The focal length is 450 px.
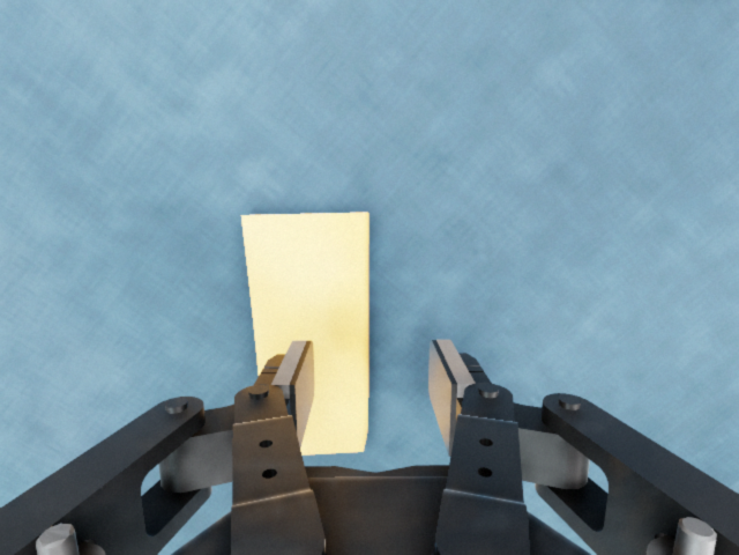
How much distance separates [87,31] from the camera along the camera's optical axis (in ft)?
0.442

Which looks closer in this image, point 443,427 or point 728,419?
point 443,427

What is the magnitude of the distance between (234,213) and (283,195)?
18 mm

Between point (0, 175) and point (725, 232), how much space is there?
257 mm

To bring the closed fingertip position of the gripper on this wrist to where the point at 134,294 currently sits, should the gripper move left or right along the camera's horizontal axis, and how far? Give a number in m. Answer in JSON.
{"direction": "left", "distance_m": 0.087}

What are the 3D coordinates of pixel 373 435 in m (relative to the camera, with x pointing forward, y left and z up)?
(0.191, -0.002, -0.067)

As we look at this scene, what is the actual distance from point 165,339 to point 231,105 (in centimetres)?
9.0

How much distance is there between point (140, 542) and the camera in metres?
0.090

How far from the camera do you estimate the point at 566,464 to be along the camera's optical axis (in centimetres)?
10.5

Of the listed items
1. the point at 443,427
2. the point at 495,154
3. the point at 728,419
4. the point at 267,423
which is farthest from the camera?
the point at 728,419

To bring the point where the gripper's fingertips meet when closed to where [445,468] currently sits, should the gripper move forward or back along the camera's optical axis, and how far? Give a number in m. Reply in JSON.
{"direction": "back", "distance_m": 0.067}

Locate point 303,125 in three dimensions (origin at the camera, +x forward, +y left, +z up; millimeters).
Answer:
(147, 22, 50)

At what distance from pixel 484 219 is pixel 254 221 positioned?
0.081 meters

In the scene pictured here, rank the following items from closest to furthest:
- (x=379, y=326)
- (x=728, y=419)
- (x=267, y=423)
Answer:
(x=267, y=423), (x=379, y=326), (x=728, y=419)

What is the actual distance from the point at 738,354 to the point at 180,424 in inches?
8.44

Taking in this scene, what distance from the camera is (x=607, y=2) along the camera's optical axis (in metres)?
0.139

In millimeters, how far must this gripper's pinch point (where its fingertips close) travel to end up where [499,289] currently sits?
59

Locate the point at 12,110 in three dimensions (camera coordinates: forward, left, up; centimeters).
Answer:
(14.1, 11.3, 5.3)

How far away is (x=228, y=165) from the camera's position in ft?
0.493

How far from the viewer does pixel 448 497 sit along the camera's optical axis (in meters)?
0.066

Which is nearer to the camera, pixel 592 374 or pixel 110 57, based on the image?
pixel 110 57

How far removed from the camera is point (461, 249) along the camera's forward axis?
0.539ft

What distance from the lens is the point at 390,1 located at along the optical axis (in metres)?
0.136

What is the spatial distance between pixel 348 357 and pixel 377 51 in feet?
0.356

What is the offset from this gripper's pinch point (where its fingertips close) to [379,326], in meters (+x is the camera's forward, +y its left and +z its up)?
(0.019, -0.003, 0.013)

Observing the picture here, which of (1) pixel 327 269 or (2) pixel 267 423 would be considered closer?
(2) pixel 267 423

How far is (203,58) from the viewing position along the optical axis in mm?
139
